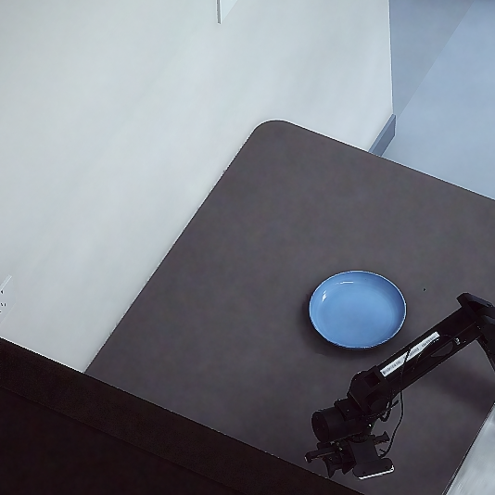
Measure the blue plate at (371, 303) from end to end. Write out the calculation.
Real size ≈ 19.8 cm
Opposite edges: (308, 310), (405, 310)
Size in pixels = 405 - 308 = 97 px
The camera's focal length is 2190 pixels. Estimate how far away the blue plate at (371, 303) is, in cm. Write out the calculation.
Distance = focal length * real size / size in pixels = 2190 * 19.8 / 97 = 447.0 cm
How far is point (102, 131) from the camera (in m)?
4.061
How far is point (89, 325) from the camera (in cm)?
435.2
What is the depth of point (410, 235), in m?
4.626
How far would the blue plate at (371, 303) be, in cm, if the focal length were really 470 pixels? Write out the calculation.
Distance = focal length * real size / size in pixels = 470 * 19.8 / 97 = 95.9 cm
